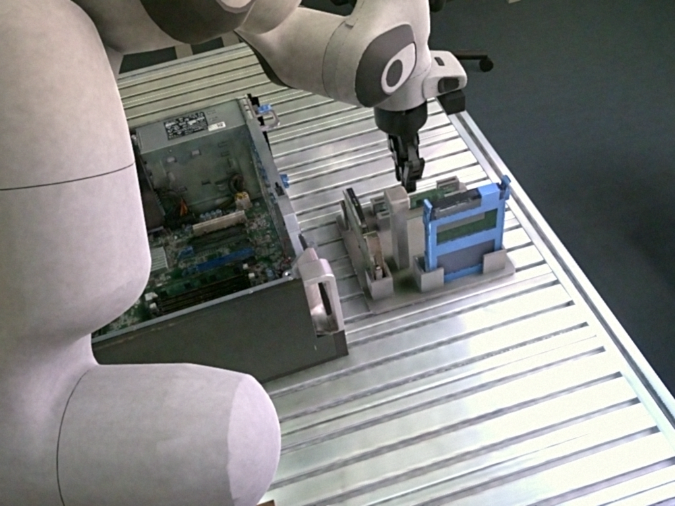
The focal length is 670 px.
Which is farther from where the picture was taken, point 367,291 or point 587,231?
point 587,231

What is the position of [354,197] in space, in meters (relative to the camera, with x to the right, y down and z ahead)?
(0.025, -0.082, 1.008)

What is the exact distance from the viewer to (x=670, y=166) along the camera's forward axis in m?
2.265

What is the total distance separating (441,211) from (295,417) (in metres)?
0.328

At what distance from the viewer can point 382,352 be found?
0.917m

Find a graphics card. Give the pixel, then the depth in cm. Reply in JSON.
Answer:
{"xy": [367, 247], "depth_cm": 92.6}

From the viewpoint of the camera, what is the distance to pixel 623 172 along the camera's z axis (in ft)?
7.449

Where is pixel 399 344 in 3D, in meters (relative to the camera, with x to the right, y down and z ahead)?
(0.085, 0.125, 0.923)

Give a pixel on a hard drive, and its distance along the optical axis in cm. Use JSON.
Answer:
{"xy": [457, 224], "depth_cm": 89.2}

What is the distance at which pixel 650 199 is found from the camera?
7.137 ft

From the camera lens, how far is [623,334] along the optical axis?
0.892 metres

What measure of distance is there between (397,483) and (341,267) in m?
0.349

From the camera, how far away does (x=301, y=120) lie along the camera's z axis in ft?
4.230

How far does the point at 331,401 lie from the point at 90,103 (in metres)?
0.583

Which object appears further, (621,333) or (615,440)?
(621,333)

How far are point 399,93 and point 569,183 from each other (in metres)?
1.564

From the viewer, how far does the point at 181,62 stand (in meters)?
1.484

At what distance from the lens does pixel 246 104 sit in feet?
3.422
